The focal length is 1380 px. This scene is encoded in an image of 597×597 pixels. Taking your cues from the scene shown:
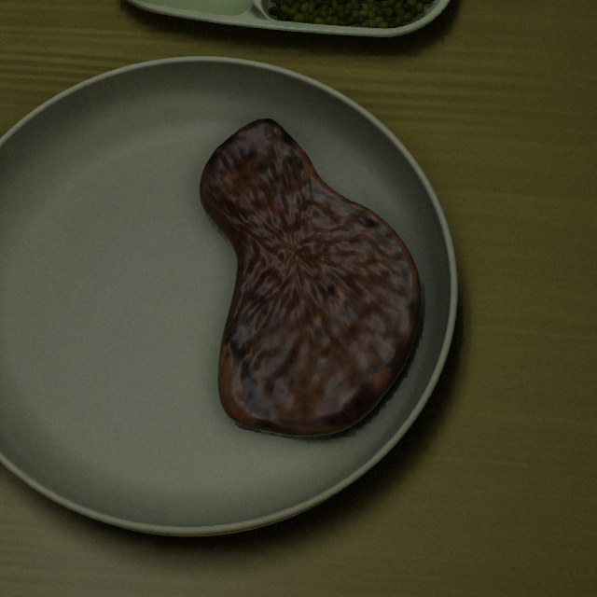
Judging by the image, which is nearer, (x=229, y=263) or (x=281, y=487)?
(x=281, y=487)

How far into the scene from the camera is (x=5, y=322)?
0.575m

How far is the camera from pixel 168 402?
56.1 centimetres

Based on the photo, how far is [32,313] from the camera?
0.577 meters

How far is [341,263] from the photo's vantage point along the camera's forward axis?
0.568m

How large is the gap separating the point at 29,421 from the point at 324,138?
17.6 centimetres

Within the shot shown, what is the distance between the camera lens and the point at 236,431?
55.6 cm

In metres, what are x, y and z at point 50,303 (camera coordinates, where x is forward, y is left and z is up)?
(0.579, 0.104, -0.002)

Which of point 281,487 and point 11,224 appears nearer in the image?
point 281,487

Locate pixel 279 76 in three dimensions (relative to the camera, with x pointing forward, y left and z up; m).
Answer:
(0.594, 0.008, 0.096)

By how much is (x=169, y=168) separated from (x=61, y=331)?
89mm

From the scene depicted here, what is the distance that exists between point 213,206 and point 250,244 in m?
0.025

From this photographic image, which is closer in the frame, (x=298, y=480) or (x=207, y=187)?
(x=298, y=480)

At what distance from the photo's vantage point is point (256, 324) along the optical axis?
1.843 feet

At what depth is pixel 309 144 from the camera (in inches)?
23.93

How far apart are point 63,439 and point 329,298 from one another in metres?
0.122

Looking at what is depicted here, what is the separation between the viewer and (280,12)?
62.9 cm

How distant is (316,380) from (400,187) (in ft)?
0.314

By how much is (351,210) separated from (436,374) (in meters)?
0.084

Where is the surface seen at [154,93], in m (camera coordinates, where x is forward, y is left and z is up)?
(0.605, 0.063, 0.090)

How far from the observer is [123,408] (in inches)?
22.05
